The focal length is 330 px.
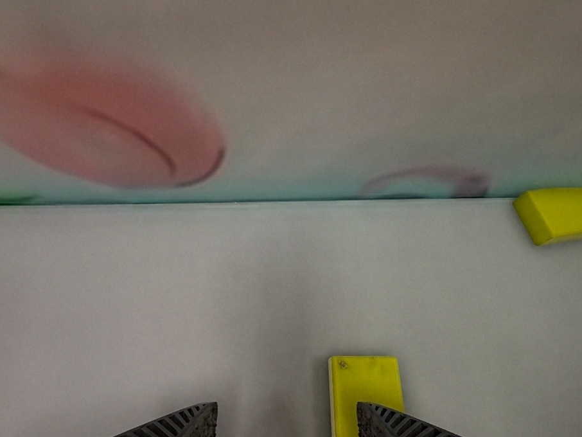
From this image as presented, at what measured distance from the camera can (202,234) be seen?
0.195 meters

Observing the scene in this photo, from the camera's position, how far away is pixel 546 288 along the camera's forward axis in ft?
0.601

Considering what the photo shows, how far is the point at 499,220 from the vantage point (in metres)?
0.202

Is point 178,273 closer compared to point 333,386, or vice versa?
point 333,386

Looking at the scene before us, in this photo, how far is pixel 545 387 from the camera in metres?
0.162

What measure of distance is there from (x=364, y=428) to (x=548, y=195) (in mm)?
170

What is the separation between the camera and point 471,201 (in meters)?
0.208

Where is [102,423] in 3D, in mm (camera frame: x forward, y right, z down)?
(152, -86, 94)

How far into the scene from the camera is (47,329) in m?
0.170

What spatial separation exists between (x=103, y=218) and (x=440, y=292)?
0.200 meters

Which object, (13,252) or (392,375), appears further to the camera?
(13,252)

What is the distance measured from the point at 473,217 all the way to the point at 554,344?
75 mm

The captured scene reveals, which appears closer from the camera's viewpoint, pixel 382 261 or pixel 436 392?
pixel 436 392

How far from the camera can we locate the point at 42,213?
0.655ft

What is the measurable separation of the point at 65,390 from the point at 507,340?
0.718 ft

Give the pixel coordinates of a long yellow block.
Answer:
[567, 206]

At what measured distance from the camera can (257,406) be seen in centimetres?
15.6

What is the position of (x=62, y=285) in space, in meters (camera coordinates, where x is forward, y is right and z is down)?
(0.180, -0.125, 0.037)
